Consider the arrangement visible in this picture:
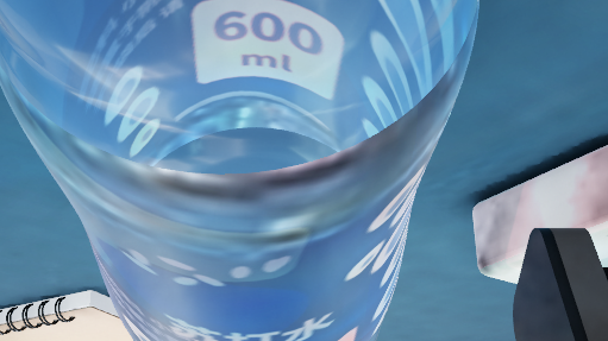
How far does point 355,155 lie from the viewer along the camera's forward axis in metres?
0.10

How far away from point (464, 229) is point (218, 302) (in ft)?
0.52

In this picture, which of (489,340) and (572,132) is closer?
(572,132)

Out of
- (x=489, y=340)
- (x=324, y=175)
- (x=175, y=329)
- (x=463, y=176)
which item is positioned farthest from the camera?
(x=489, y=340)

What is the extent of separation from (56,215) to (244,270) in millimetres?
164

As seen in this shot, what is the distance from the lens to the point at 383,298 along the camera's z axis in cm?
18.2

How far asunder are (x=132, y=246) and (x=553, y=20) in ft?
0.35

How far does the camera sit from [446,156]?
0.24 meters

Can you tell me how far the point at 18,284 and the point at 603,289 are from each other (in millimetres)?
265

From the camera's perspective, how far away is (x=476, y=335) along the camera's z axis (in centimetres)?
39.2

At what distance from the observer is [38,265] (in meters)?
0.32

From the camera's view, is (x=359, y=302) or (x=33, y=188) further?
(x=33, y=188)

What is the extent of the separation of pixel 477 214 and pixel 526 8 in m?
0.09

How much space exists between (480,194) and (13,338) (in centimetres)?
21.5

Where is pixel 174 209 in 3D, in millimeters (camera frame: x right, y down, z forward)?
(-16, 5, 107)

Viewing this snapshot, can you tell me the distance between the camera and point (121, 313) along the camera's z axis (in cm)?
18.1

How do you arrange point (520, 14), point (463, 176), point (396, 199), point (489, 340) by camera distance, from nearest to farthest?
1. point (396, 199)
2. point (520, 14)
3. point (463, 176)
4. point (489, 340)

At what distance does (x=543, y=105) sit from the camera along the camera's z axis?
0.22 metres

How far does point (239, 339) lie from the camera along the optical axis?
15.9 centimetres

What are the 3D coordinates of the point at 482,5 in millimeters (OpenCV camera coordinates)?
(37, -34, 181)

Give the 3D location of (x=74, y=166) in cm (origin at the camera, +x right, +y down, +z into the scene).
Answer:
(-2.8, 0.0, 10.8)

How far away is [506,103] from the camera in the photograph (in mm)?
216

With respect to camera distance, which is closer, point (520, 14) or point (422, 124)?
point (422, 124)
